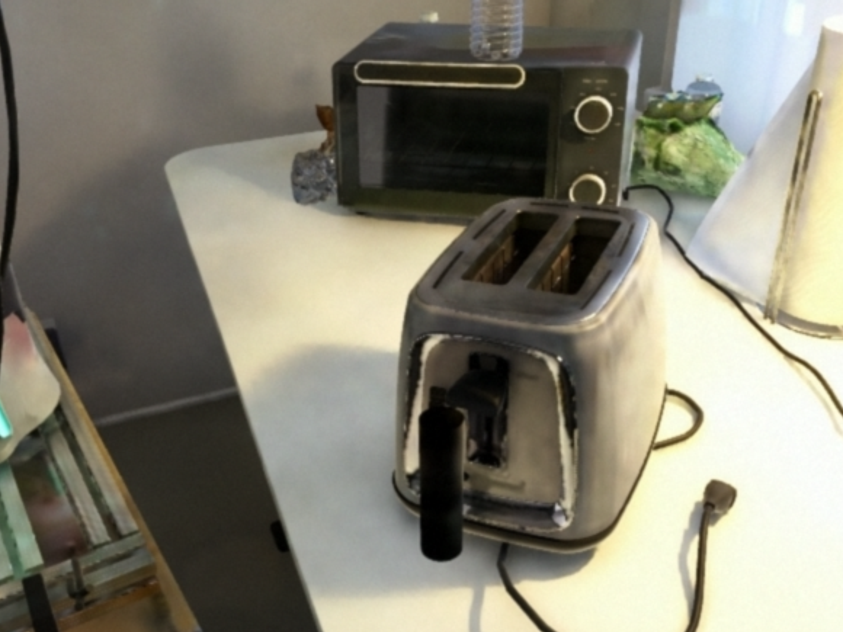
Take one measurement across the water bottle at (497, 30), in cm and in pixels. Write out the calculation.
Physical size ≈ 6.2 cm
Endpoints: (469, 30), (523, 30)
Size in pixels = 523 − 469 = 54 px
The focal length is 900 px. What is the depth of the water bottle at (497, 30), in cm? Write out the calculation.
Depth = focal length × physical size / size in pixels = 900 × 6.2 / 54 = 103.3 cm
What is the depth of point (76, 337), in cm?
198.8
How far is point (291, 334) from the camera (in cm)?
94.4
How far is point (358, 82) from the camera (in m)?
1.118
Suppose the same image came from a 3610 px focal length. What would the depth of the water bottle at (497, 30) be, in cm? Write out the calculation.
Depth = focal length × physical size / size in pixels = 3610 × 6.2 / 54 = 414.5 cm
